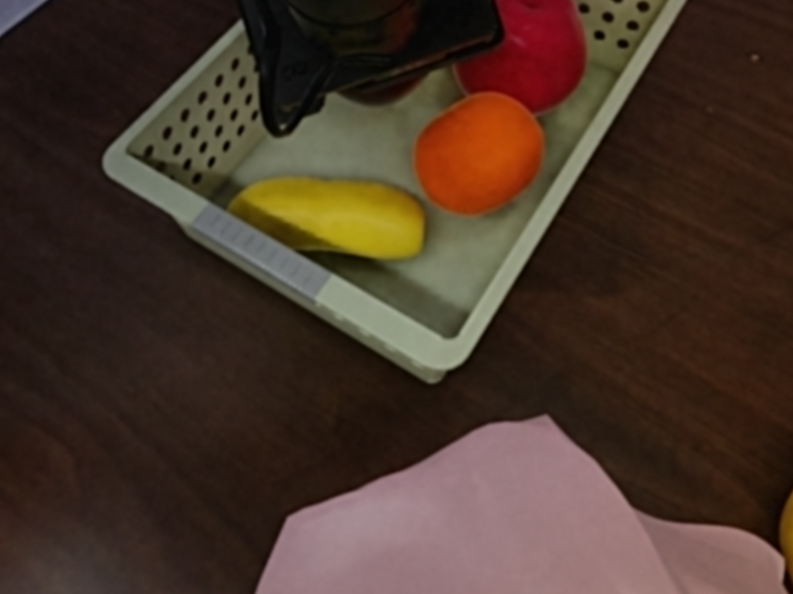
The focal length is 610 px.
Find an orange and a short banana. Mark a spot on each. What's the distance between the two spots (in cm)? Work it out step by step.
Orange: pixel (478, 180), depth ≈ 32.3 cm
Short banana: pixel (367, 225), depth ≈ 33.8 cm
Gap in the image plane ≈ 6.2 cm
Depth gap = 33.8 - 32.3 = 1.5 cm
Straight-line distance = √(gap in the image plane² + depth gap²) = √(6.2² + 1.5²) = 6.4 cm
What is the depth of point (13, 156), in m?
0.433
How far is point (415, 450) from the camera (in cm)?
31.6
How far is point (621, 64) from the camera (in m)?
0.416
